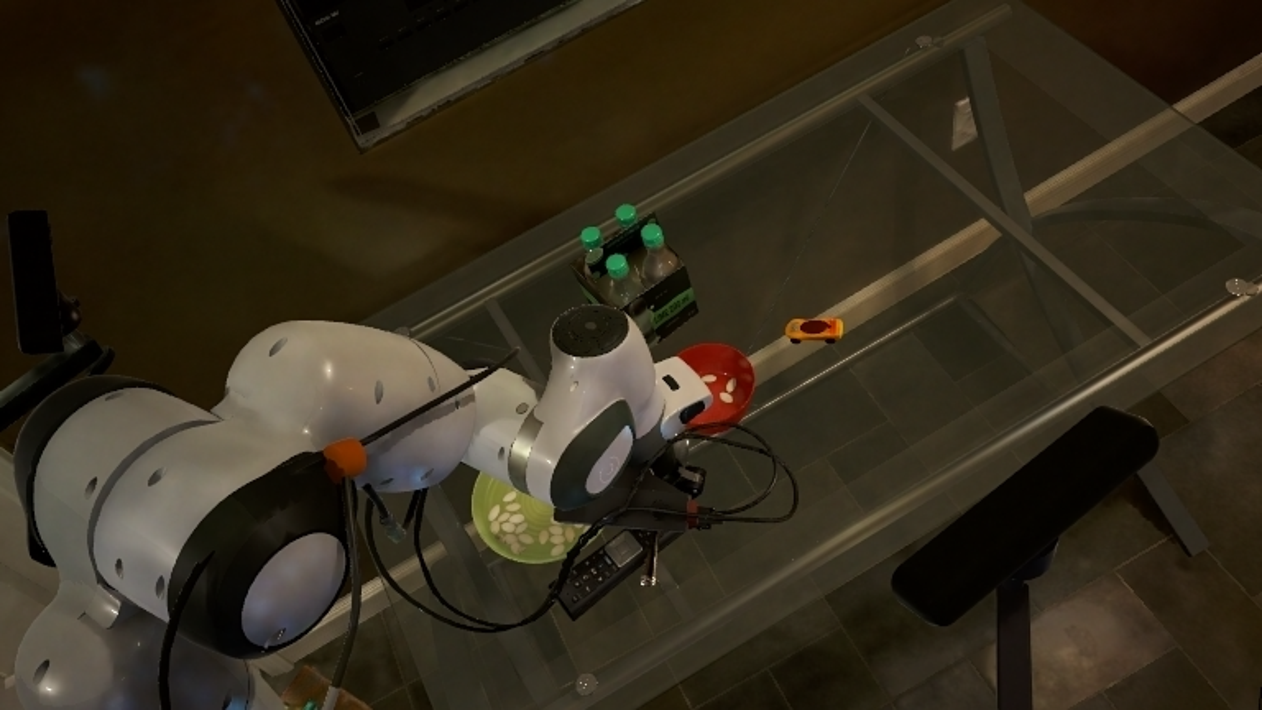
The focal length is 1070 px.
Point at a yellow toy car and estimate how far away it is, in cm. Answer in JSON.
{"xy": [814, 331], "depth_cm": 136.2}
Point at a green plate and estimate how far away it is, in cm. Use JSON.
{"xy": [485, 487], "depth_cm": 134.6}
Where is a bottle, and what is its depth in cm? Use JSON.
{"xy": [630, 286], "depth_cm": 133.0}
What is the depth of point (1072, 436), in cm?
62.1
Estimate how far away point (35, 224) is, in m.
1.031
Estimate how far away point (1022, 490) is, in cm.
60.4
